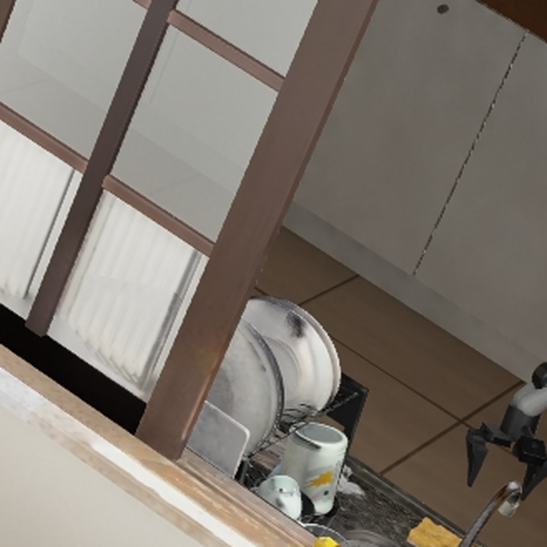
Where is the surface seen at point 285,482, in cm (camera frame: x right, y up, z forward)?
(1.7, -30.2, 375.9)

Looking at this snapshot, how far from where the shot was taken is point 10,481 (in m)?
3.735

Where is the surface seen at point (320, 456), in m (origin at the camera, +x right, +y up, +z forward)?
(0.070, -0.274, 3.914)

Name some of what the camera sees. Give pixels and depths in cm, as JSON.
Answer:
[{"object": "tap", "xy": [499, 499], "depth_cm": 363.1}, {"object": "black dish rack", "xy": [340, 413], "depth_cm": 409.9}, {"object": "yellow sponge", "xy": [419, 536], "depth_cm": 418.3}]

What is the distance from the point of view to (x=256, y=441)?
12.392 ft

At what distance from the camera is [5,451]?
12.225 feet

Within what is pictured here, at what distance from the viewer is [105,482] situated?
11.979 feet

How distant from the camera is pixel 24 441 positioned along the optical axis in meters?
3.706

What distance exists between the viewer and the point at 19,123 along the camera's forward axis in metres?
3.685

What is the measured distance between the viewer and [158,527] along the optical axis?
3624 millimetres

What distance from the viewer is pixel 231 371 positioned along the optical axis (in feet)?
12.281

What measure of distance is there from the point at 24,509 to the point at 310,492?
45.5 centimetres
